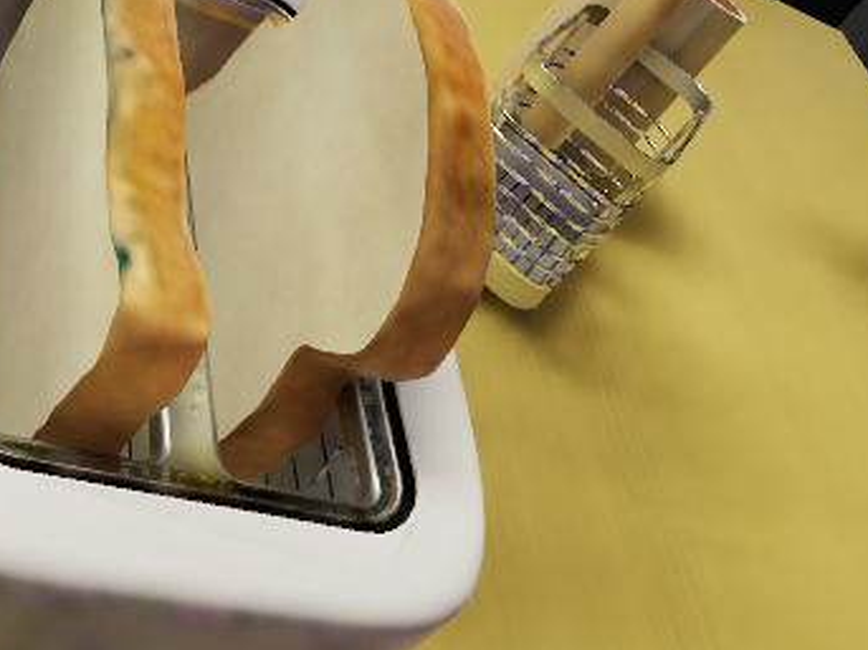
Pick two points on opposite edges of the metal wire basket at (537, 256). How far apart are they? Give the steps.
Real size ≈ 7.6 cm
Edge pixels: (496, 93), (624, 214)
Apparent size = √((624 - 496)² + (214 - 93)²) = 176 px
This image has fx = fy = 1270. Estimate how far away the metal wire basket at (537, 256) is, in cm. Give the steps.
Depth = focal length · real size / apparent size = 1270 · 7.6 / 176 = 54.8 cm
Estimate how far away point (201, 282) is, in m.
0.20
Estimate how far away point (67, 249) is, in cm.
21.8
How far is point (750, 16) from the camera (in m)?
1.02
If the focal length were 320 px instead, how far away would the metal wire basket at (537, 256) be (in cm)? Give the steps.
Depth = focal length · real size / apparent size = 320 · 7.6 / 176 = 13.8 cm
